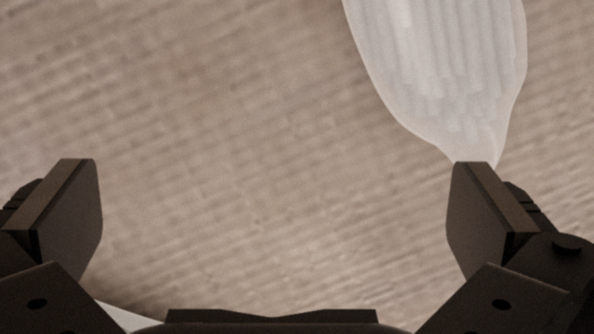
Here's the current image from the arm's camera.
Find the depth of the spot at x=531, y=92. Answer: 30.8 cm
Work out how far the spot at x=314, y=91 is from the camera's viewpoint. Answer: 30.3 cm
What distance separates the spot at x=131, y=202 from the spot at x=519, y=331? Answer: 27.0 cm
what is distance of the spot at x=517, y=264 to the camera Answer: 10.1 cm
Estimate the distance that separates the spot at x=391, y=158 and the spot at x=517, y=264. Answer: 21.9 cm
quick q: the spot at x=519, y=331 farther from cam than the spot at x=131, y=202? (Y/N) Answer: N
